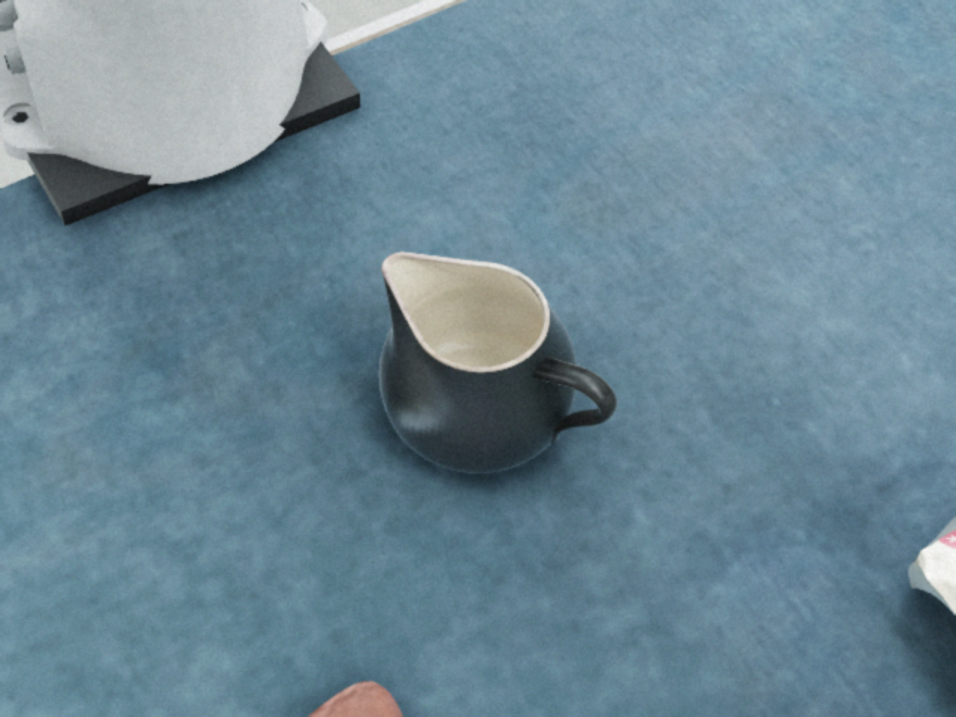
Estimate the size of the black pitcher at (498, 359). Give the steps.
Physical size ≈ 9.3 cm
Endpoints: (496, 471), (500, 264)
Size in pixels = √((500 - 496)² + (471 - 264)²) = 207 px
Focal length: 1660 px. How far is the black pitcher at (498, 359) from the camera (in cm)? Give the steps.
Depth = focal length × physical size / size in pixels = 1660 × 9.3 / 207 = 74.6 cm
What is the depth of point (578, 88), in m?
0.911
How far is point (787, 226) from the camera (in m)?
0.854
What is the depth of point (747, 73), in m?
0.919
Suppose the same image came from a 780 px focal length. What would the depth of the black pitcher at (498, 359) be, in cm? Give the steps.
Depth = focal length × physical size / size in pixels = 780 × 9.3 / 207 = 35.0 cm
